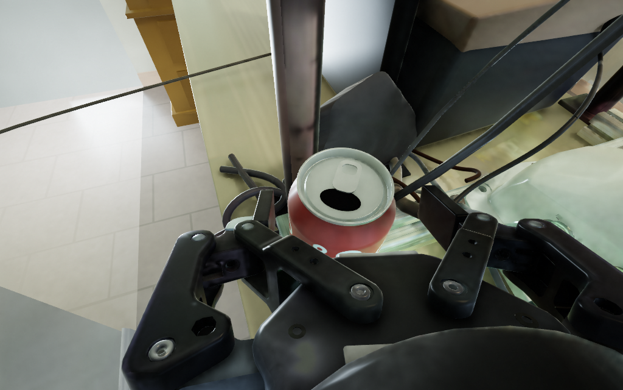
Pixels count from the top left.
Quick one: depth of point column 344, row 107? 28.0 centimeters.
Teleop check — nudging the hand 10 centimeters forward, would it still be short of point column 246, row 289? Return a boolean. False
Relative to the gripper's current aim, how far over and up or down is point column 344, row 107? Right by 2.0 centimeters and up by 3.5 centimeters.
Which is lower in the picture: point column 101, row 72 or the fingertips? The fingertips.
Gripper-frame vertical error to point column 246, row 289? Down by 12.6 centimeters.
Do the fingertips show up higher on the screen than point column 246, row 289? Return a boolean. True.
